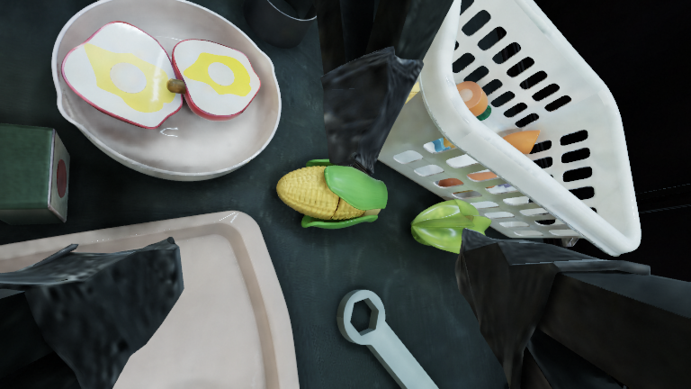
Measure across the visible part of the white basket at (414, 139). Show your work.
Real size ≈ 19.9 cm
Edges: (491, 227), (581, 56)
Size in the image = √((581 - 491)² + (227 - 56)²) = 193 px
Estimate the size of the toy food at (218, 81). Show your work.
Real size ≈ 5.4 cm
Edges: (203, 39), (233, 118)
Size in the image = √((233 - 203)² + (118 - 39)²) = 85 px
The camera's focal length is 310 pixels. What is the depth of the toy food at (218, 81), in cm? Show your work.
Distance from the camera = focal length × real size / size in the image = 310 × 5.4 / 85 = 19.7 cm
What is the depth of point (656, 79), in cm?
35.2
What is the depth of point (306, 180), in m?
0.208
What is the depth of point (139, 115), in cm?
17.4
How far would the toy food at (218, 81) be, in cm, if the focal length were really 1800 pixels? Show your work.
Distance from the camera = focal length × real size / size in the image = 1800 × 5.4 / 85 = 114.4 cm
